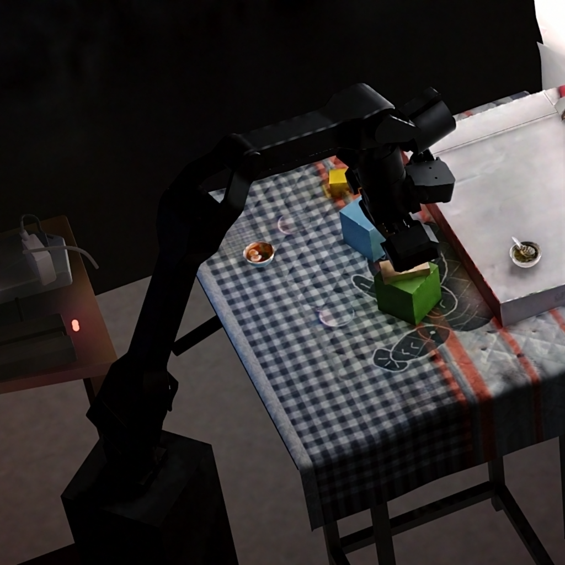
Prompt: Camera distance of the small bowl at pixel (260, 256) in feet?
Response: Approx. 9.8 ft.

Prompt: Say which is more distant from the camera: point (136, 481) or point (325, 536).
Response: Point (325, 536).

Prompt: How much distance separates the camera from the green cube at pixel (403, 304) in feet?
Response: Approx. 9.4 ft.

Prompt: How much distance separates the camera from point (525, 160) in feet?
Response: Approx. 10.0 ft.

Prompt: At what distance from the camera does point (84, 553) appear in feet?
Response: Approx. 9.3 ft.

